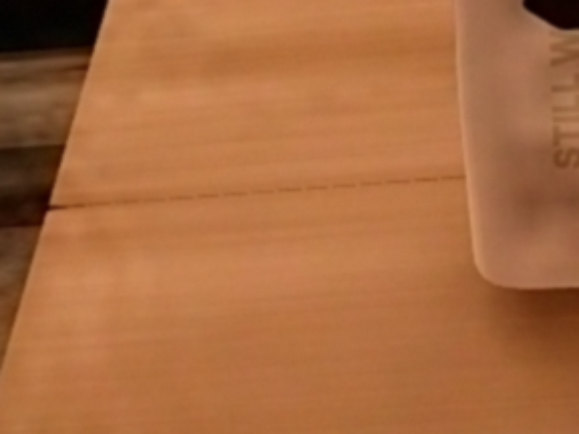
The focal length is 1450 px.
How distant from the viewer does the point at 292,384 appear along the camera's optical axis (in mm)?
421

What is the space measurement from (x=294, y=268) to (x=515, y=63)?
0.133 meters

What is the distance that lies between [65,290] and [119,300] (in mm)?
19

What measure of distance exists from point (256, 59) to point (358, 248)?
113mm

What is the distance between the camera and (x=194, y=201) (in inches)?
19.20

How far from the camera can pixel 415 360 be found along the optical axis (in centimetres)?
42.0

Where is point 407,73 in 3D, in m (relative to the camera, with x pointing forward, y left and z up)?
(0.522, -0.042, 0.052)

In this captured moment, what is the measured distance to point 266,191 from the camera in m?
0.486

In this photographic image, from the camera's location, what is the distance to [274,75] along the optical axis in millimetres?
533

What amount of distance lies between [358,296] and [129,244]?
82mm

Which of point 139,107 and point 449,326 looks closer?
point 449,326

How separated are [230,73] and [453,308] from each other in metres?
0.150

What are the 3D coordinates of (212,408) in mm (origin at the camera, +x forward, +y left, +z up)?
(419, 22, -55)

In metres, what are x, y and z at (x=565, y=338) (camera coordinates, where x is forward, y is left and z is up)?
(0.416, -0.080, -0.035)

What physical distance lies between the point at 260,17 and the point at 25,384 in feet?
0.621

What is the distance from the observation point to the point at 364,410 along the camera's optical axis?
0.409m

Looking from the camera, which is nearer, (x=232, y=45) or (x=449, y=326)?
(x=449, y=326)

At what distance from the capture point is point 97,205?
49.4 centimetres

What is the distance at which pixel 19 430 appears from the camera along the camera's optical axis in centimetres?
42.5

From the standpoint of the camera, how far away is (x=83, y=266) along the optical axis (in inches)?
18.62
